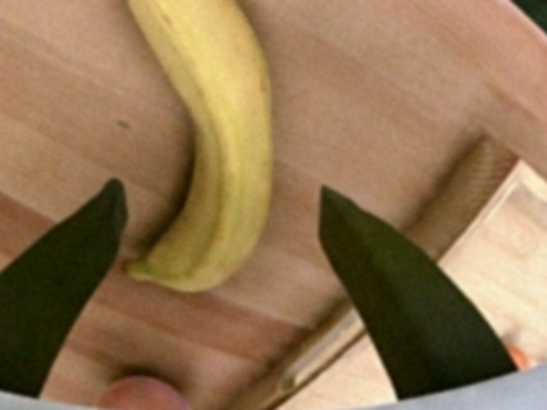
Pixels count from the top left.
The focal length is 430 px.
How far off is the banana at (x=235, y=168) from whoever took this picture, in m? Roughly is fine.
~0.16m.

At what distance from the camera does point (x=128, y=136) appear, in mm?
~191mm.

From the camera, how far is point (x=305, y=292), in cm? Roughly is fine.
~25cm.

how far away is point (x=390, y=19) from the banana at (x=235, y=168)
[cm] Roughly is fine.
~10cm.

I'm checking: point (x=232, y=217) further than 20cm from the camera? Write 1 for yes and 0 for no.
0

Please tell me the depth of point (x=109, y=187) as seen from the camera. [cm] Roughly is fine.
~13cm.

